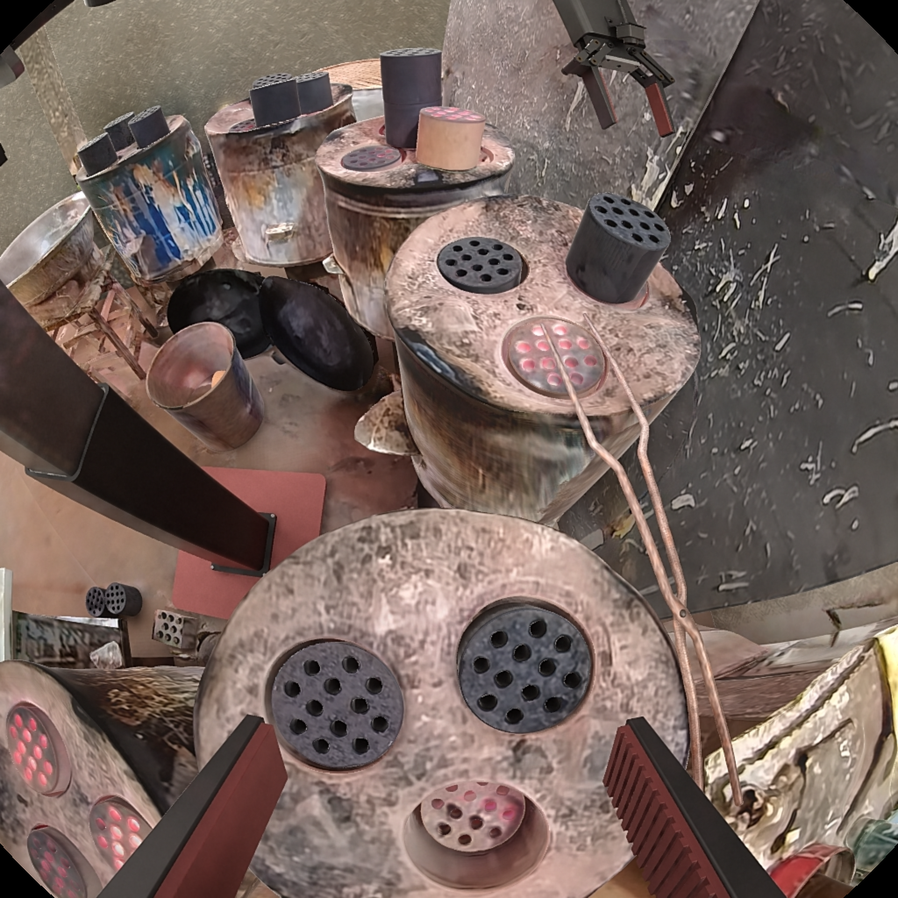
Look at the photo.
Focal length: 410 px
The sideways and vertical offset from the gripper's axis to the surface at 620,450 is 201 millimetres right and 57 millimetres up.
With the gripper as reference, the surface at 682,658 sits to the right.
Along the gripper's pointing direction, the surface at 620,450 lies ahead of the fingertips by 364 millimetres.
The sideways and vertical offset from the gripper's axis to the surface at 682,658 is 174 millimetres right and 86 millimetres down.
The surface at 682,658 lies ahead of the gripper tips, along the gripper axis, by 148 millimetres.
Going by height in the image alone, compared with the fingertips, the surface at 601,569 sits higher.
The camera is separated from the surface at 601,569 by 294 millimetres.
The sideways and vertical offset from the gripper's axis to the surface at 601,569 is 119 millimetres right and 26 millimetres down.
